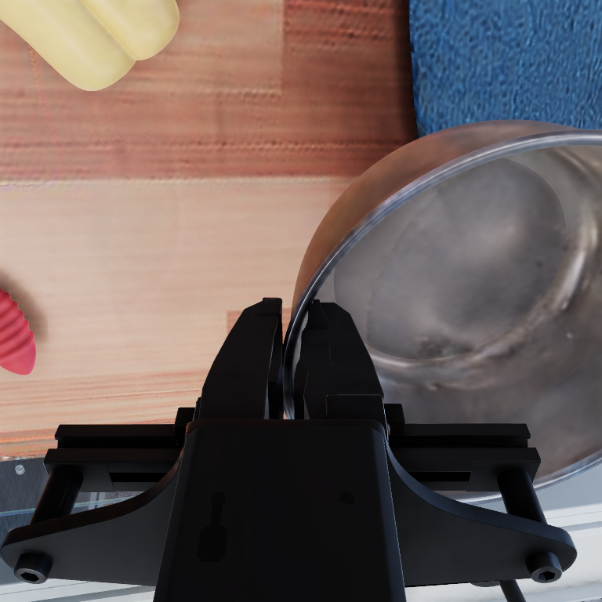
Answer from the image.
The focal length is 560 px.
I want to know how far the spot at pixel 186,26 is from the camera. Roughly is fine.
0.17 metres
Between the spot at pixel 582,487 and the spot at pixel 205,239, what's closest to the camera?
the spot at pixel 205,239
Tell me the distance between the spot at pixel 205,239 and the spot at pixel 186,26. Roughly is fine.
0.08 metres
